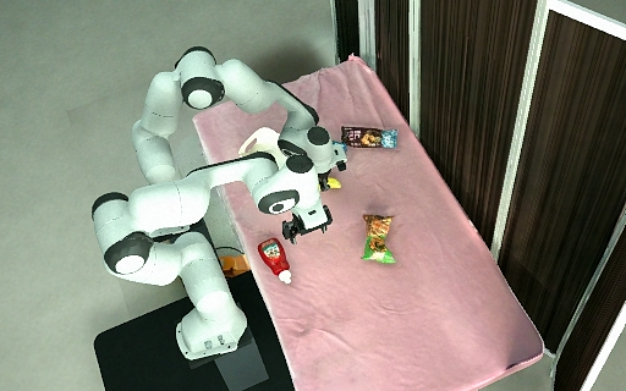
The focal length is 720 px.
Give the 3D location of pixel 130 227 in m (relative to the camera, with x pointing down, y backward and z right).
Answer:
(0.076, -1.705, -0.430)

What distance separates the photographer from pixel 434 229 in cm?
244.4

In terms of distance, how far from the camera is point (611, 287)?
1909 mm

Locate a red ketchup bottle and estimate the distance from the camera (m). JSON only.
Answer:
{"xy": [273, 247], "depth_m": 2.419}

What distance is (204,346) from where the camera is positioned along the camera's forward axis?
2223 mm

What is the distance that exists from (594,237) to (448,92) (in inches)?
25.83

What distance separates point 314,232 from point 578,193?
0.876 meters

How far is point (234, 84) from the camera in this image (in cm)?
210.6

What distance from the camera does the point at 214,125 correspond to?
2.836m

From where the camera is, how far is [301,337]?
2249 mm

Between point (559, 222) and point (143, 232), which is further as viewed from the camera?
point (559, 222)

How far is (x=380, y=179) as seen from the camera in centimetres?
259.5

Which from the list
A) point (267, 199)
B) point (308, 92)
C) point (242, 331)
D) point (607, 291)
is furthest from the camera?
point (308, 92)

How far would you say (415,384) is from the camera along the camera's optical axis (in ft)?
6.990

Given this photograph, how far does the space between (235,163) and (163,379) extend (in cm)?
128.6

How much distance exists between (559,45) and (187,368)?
73.12 inches

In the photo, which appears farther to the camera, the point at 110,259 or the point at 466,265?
the point at 466,265

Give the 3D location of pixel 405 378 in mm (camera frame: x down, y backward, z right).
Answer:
(541, -2144, 273)
